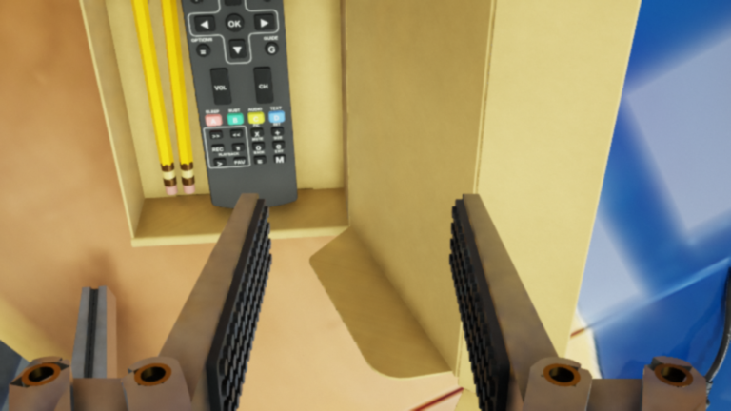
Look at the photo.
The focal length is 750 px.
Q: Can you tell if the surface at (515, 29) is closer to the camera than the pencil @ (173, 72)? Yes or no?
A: yes
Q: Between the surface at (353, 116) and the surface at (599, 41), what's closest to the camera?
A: The surface at (599, 41) is closer to the camera.
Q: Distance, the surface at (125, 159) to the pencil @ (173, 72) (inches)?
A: Estimated: 2.1 in.
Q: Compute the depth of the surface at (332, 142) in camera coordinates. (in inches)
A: Maybe 16.8 in.
